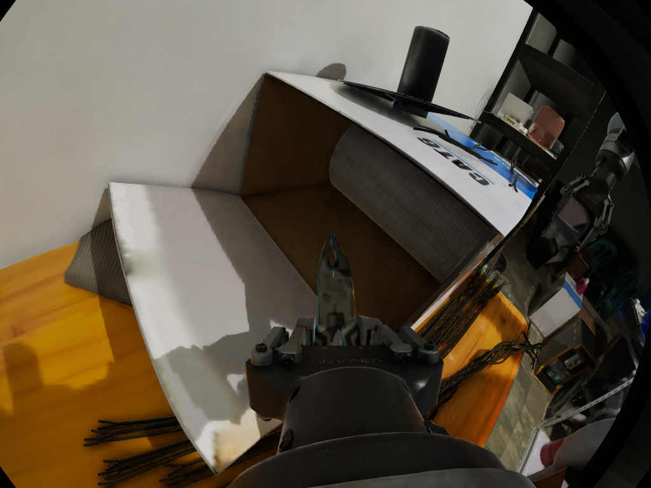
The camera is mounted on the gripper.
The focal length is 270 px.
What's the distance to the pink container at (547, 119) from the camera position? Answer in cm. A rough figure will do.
78
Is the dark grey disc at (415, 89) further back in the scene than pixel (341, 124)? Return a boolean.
false
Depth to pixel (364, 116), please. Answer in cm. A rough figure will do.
27
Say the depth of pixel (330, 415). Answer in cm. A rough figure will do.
6
